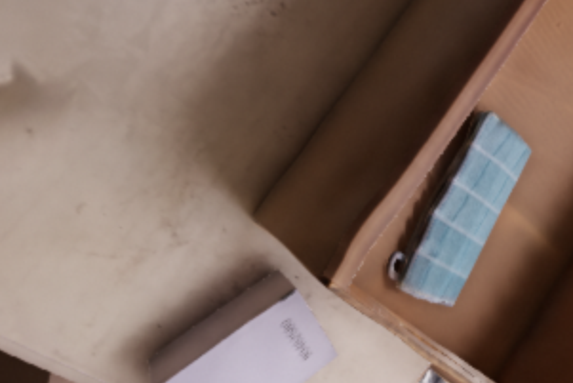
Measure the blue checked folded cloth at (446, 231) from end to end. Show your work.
Physical span ≈ 13.7 cm
Edges: (413, 297), (503, 120)
Apparent span = √((503 - 413)² + (297 - 120)²) = 199 px
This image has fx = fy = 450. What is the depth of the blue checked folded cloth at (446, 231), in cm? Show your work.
Depth = focal length · physical span / apparent span = 450 · 13.7 / 199 = 31.0 cm
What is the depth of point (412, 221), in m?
0.32
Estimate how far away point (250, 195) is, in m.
0.27
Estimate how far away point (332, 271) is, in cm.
17.5
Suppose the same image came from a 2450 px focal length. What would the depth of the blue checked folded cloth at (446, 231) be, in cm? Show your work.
Depth = focal length · physical span / apparent span = 2450 · 13.7 / 199 = 168.7 cm
